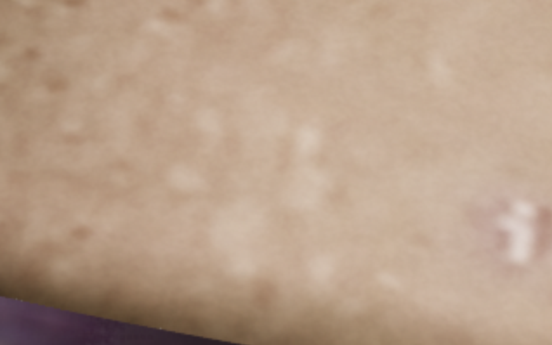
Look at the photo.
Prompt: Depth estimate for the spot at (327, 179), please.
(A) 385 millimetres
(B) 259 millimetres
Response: B

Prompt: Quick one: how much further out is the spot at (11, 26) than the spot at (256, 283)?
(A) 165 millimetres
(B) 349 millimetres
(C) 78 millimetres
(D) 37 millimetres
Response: D

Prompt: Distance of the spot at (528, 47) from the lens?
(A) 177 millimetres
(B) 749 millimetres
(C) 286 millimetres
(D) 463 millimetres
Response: C

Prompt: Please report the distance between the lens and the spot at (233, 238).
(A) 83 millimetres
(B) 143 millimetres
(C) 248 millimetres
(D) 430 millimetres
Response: C

